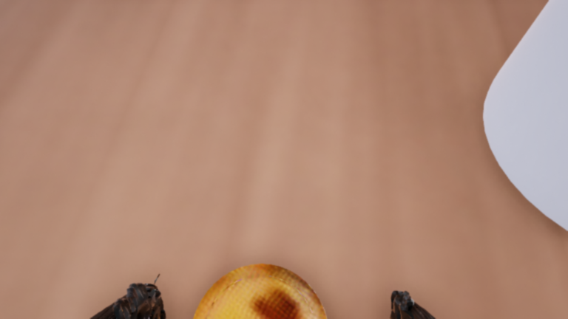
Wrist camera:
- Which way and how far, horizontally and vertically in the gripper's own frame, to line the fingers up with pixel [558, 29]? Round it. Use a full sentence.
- To line the gripper up with pixel [558, 29] in its own frame, it should move 8 cm to the right and 7 cm up.
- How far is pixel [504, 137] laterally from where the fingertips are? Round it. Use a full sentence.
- The lateral move that lines the hand up with pixel [504, 137] is 7 cm to the right.
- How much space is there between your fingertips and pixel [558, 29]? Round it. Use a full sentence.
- Pixel [558, 29] sits 11 cm from the gripper's fingertips.
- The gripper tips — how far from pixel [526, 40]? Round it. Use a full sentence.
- Distance from the claw tips to pixel [526, 40] is estimated at 11 cm.
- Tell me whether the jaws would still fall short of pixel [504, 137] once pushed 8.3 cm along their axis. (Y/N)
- N
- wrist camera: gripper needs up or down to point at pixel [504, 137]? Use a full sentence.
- Judging by the wrist camera, the tool tip reaches alignment with pixel [504, 137] by moving up.
